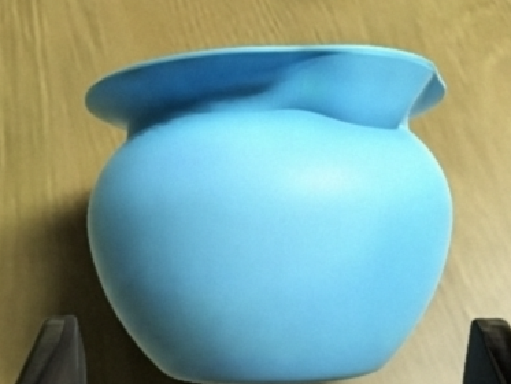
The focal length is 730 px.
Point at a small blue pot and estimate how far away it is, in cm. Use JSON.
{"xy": [339, 264], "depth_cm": 15.9}
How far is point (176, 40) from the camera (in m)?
0.294
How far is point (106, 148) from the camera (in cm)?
27.1
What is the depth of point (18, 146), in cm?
27.1
